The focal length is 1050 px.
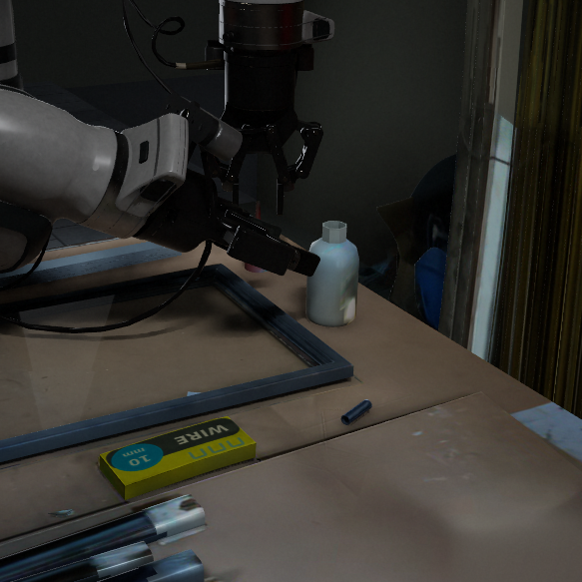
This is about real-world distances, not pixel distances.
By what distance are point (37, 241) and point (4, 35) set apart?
45.7cm

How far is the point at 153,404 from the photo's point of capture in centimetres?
88.2

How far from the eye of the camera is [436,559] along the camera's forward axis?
725 millimetres

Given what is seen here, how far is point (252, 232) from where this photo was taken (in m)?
0.936

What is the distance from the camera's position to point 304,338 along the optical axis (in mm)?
1007

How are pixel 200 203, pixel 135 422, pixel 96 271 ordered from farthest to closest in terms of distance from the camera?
1. pixel 96 271
2. pixel 200 203
3. pixel 135 422

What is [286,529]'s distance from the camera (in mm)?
750

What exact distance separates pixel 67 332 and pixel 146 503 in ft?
0.964

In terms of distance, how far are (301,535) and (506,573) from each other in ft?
0.469

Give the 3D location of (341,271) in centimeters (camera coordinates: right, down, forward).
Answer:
(5.0, -2.0, 104.2)

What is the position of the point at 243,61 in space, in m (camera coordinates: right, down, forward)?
(-0.049, -0.236, 1.081)

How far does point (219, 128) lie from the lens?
35.15 inches

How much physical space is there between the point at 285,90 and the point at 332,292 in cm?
22.3

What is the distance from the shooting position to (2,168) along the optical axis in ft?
2.765

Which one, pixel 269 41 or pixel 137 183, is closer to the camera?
pixel 137 183

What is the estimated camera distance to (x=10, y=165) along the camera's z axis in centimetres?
84.3

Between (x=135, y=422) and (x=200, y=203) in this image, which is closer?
(x=135, y=422)
